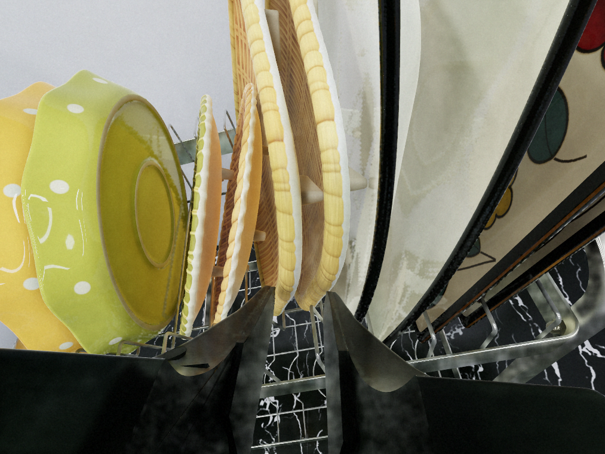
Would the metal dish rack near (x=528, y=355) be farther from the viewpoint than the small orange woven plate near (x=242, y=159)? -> Yes.
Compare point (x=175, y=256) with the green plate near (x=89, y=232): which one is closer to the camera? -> The green plate near (x=89, y=232).
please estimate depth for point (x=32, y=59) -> 16.3 inches.
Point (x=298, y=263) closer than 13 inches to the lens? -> Yes.
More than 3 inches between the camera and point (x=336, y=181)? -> Yes.
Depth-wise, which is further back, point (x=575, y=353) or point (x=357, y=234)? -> Point (x=575, y=353).
